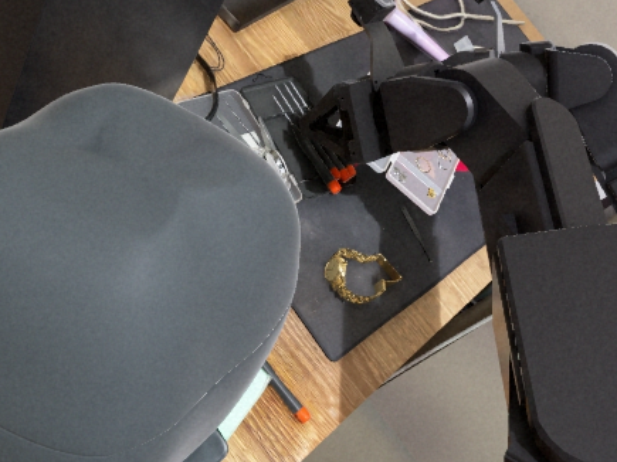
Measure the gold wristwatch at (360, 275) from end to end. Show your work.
Actual size: about 5.4 cm
Edges: (339, 251), (379, 296)
Apparent size = sqrt((379 - 339)^2 + (296 - 251)^2) = 60 px
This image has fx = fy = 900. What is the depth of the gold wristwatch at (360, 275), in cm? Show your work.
Depth = focal length * actual size / apparent size = 900 * 5.4 / 60 = 81.0 cm
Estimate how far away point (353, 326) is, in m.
0.79
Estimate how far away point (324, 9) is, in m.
0.98
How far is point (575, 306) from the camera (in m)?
0.52
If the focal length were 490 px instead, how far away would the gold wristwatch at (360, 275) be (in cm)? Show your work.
Depth = focal length * actual size / apparent size = 490 * 5.4 / 60 = 44.1 cm
